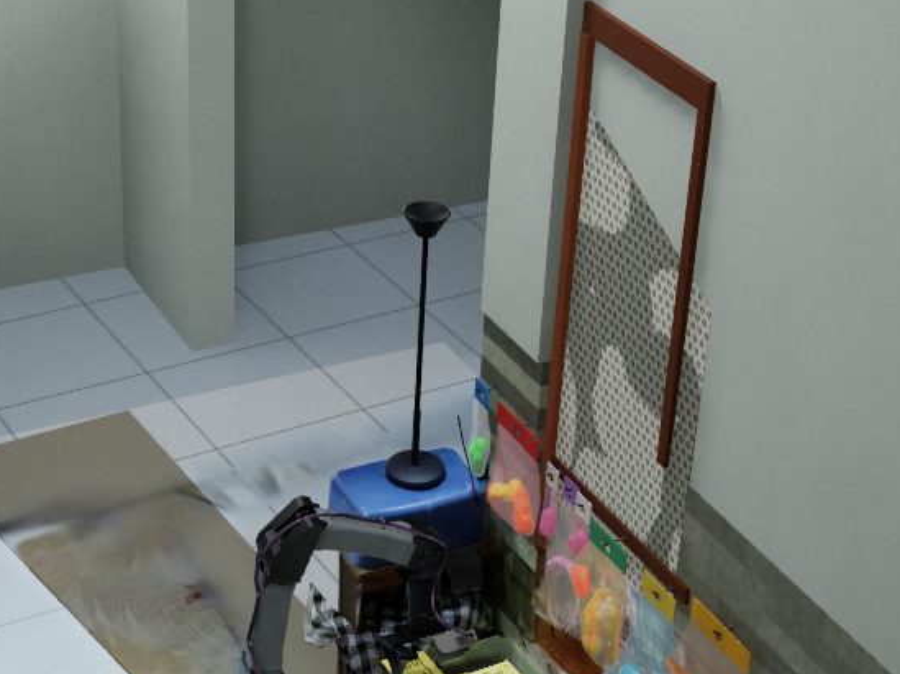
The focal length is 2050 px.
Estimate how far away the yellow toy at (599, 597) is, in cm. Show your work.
Actual size ≈ 24.2 cm
Edge pixels: (599, 525), (599, 665)
Size in pixels = 665 - 525 = 140 px
Distance from the camera = focal length · actual size / size in pixels = 2050 · 24.2 / 140 = 354.4 cm
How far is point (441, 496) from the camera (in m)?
3.640
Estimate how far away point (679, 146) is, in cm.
302.5
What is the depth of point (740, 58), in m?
2.846
